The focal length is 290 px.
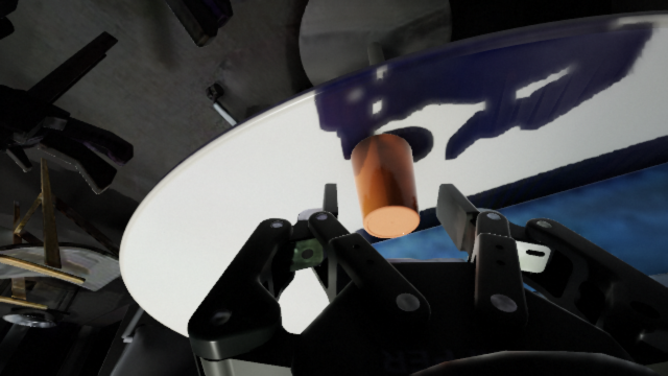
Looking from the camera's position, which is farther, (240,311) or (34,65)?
(34,65)

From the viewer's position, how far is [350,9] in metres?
1.04

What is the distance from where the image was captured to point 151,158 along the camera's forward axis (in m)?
1.61

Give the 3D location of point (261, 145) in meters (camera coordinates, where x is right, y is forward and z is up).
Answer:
(-0.046, 0.184, 0.027)

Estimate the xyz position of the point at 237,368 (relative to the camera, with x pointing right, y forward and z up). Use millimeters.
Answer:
(-25, 75, -47)

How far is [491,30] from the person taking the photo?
111.3 cm

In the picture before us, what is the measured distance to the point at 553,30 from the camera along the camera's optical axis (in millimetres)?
132

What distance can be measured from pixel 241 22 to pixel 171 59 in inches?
13.79

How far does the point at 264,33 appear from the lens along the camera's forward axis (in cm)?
111.6

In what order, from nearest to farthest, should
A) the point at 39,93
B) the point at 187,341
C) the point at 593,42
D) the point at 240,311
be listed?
the point at 240,311
the point at 593,42
the point at 39,93
the point at 187,341

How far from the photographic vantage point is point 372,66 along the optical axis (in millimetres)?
149

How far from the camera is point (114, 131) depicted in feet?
4.81

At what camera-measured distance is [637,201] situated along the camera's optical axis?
0.18 m

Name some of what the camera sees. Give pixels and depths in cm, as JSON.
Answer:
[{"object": "lounge chair", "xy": [54, 256], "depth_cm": 144.3}]

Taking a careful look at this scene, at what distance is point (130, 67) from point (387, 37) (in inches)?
42.20

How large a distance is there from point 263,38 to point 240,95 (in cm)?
29.3
